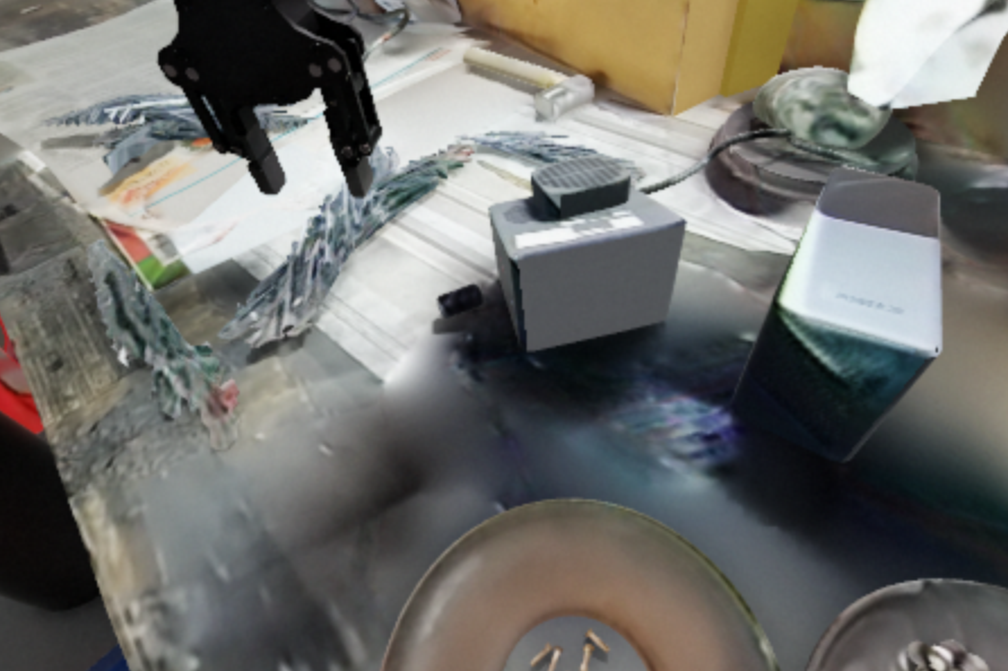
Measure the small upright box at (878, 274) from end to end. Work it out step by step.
True size ≈ 12.4 cm
Edges: (800, 444), (921, 183)
Size in the image = √((921 − 800)² + (444 − 183)²) = 288 px
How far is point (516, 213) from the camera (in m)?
0.250
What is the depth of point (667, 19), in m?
0.354
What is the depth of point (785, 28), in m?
0.383
